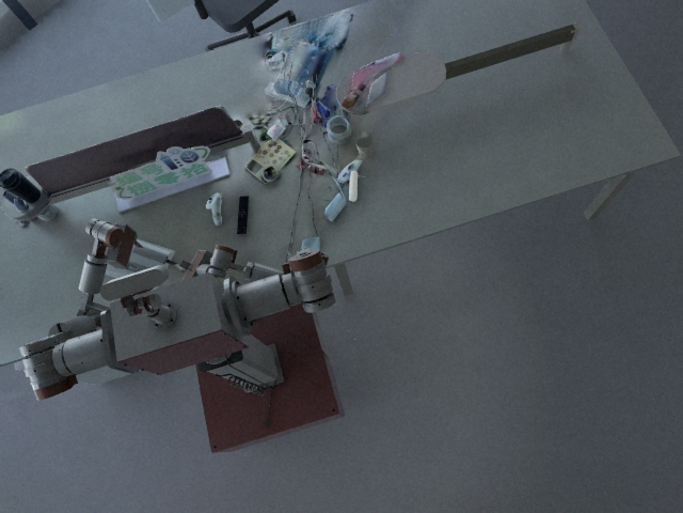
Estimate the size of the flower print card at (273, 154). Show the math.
Physical size ≈ 13.2 cm
Edges: (265, 166), (283, 142)
Size in the image = √((283 - 265)² + (166 - 142)²) = 30 px
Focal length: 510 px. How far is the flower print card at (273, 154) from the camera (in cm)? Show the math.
Distance from the camera = focal length × physical size / size in the image = 510 × 13.2 / 30 = 224.4 cm
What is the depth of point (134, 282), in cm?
121.8
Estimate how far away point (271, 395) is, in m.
2.259
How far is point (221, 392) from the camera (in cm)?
229.5
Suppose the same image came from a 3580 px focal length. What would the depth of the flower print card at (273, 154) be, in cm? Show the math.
Distance from the camera = focal length × physical size / size in the image = 3580 × 13.2 / 30 = 1575.2 cm
